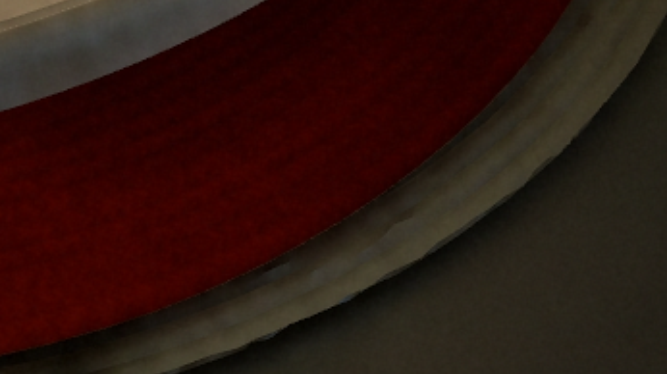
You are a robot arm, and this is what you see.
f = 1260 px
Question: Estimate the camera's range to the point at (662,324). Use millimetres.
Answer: 239

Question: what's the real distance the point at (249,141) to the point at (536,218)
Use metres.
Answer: 0.059

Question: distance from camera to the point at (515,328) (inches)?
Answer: 9.4

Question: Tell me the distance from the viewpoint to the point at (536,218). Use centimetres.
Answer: 25.3

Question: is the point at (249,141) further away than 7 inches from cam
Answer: Yes.

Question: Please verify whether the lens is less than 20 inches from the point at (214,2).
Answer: Yes.

